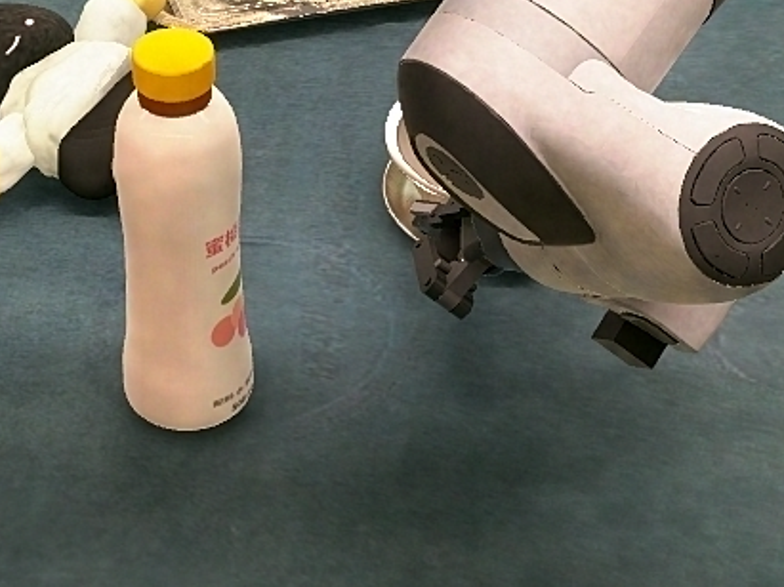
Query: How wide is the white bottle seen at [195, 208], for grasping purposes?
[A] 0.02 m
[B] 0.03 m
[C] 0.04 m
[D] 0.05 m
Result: D
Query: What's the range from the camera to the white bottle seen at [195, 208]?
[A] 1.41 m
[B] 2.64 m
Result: A
